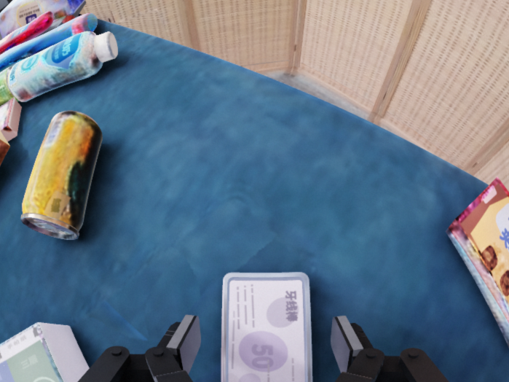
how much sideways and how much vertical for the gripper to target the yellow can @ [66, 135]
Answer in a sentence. That's 6.9 in to the left and 4.7 in up.
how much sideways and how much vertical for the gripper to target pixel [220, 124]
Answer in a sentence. That's 1.8 in to the left and 5.5 in up.
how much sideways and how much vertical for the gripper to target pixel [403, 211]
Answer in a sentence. That's 4.7 in to the right and 2.2 in up.
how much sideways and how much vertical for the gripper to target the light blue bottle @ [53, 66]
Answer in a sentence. That's 11.1 in to the left and 8.8 in up.
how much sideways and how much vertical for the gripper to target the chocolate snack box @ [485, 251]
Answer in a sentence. That's 6.5 in to the right and 1.1 in up.
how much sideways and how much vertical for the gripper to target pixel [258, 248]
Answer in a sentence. That's 0.2 in to the left and 1.3 in up.
